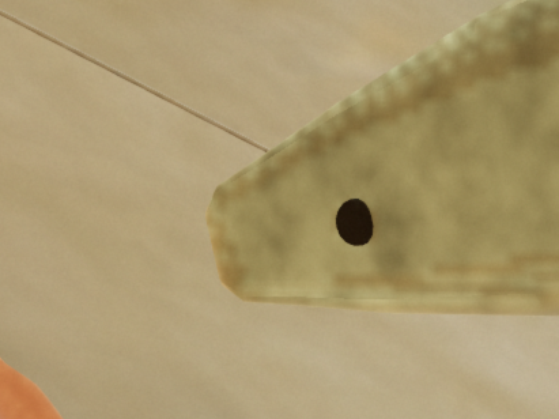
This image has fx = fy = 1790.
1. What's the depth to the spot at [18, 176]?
About 407 millimeters from the camera.
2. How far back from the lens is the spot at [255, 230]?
It's about 252 millimeters away.
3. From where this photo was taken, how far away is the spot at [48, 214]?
It's 402 millimeters away.
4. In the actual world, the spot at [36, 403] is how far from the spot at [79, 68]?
Estimated: 146 millimeters.
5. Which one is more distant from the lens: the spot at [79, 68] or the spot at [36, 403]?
The spot at [79, 68], it's more distant.
